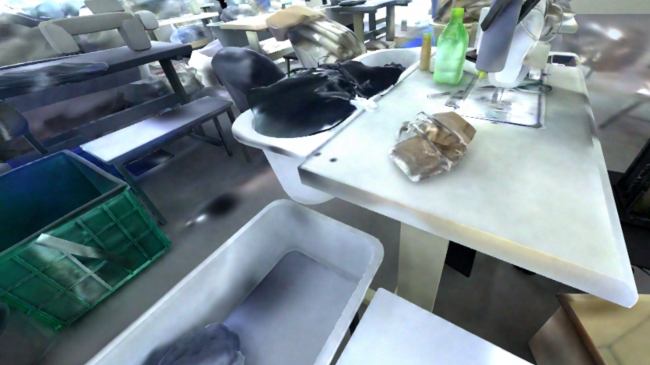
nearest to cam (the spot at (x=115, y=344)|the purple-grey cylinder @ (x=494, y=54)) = purple-grey cylinder @ (x=494, y=54)
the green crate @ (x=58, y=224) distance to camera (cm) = 105.8
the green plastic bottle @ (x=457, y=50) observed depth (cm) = 68.0
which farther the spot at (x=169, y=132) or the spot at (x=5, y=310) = spot at (x=169, y=132)
